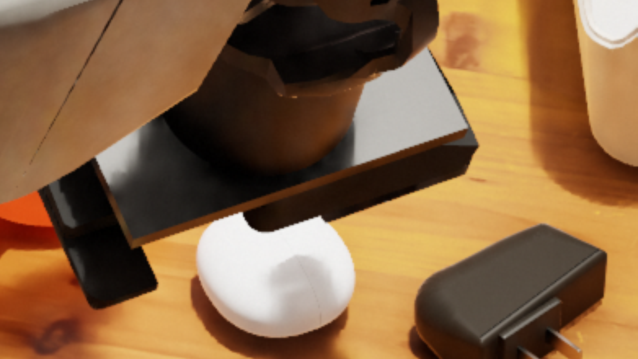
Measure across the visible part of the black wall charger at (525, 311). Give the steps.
Real span ≈ 6.3 cm
Opposite edges: (437, 355), (606, 272)
Apparent span = √((606 - 437)² + (355 - 272)²) = 188 px
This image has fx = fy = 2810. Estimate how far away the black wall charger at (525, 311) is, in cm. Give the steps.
Depth = focal length × real span / apparent span = 2810 × 6.3 / 188 = 94.2 cm
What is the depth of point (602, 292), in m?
0.91
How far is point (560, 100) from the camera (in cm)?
98.8
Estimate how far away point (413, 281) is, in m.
0.93
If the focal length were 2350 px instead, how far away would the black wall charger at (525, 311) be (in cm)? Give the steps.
Depth = focal length × real span / apparent span = 2350 × 6.3 / 188 = 78.8 cm
